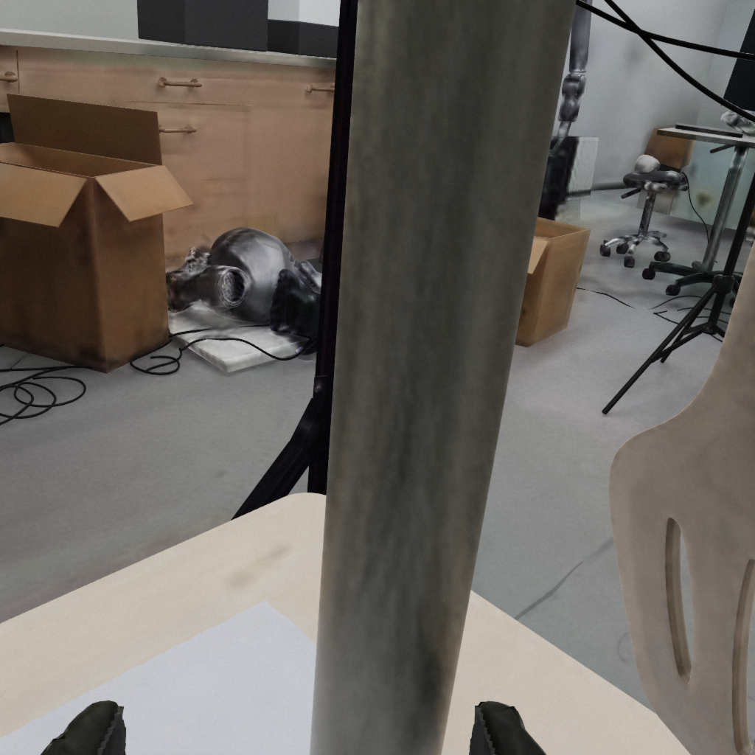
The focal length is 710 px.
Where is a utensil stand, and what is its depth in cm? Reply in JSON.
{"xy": [433, 209], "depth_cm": 6.2}
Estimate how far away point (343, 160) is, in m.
1.064
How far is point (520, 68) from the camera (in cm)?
5.8
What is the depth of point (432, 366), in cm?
6.8
